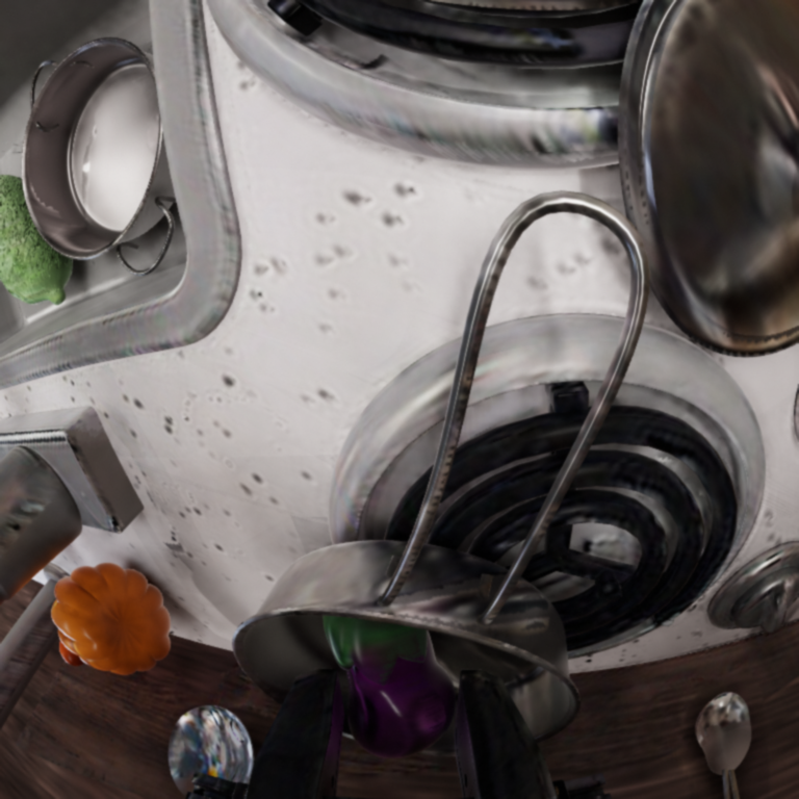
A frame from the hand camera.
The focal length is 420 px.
Operator: How far away from the fingertips is the silver metal pot at (x=74, y=134)?
(A) 127 millimetres
(B) 270 millimetres
Robot: (B) 270 millimetres
Operator: Am I to the right of the orange pumpkin at (x=110, y=628), meaning I should slide left?
(A) No
(B) Yes
Robot: (B) Yes
Operator: How far above or below the gripper's pointing line does the spot at (x=110, y=211) sit in the in-hand camera?
(A) up by 159 millimetres
(B) down by 159 millimetres
Robot: (A) up by 159 millimetres
Operator: Could you work out how far sideways the hand has to go to line up with the spot at (x=727, y=618)?
(A) left by 135 millimetres
(B) right by 135 millimetres
Robot: (B) right by 135 millimetres
Operator: What's the along-axis gap between the gripper tips and the orange pumpkin at (x=110, y=628)?
(A) 42 millimetres
(B) 22 millimetres
Robot: (B) 22 millimetres
